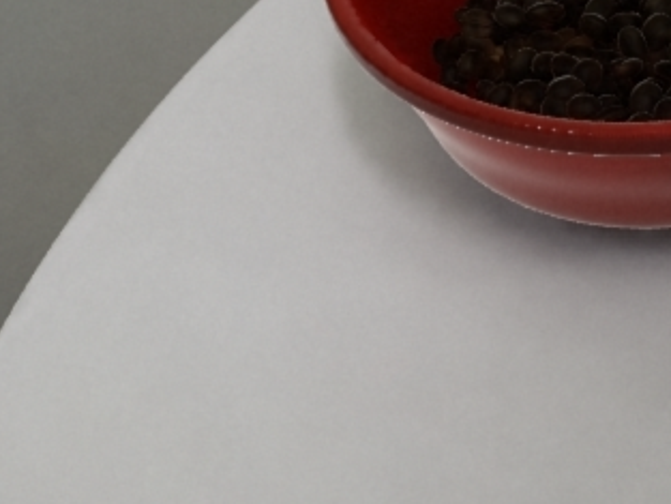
<question>Let me know the depth of the spot at (x=191, y=7).
(a) 85 cm
(b) 11 cm
(c) 22 cm
(d) 43 cm</question>
<answer>(a) 85 cm</answer>
<question>i need the depth for the spot at (x=350, y=472)
(a) 45 cm
(b) 80 cm
(c) 25 cm</question>
<answer>(a) 45 cm</answer>
<question>I'd like the distance from the camera to the spot at (x=91, y=1).
(a) 173 cm
(b) 84 cm</question>
<answer>(b) 84 cm</answer>
